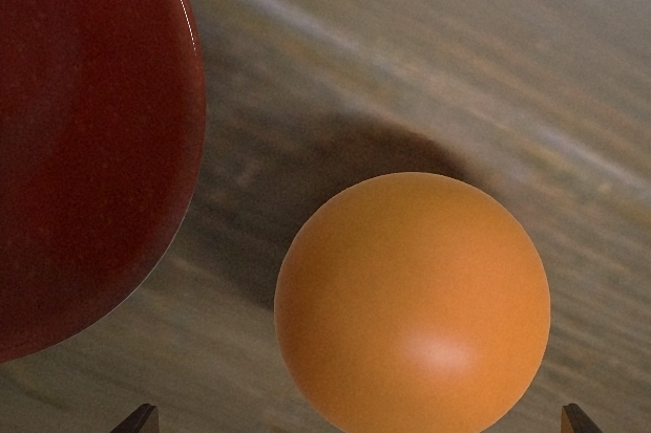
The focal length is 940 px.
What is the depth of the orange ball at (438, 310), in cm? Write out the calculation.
Real size ≈ 7.1 cm
Edges: (274, 310), (549, 310)
Size in the image = 549 − 274 = 275 px
Distance = focal length × real size / size in the image = 940 × 7.1 / 275 = 24.3 cm
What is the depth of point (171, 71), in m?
0.221
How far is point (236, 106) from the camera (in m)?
0.274
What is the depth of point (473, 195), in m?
0.248
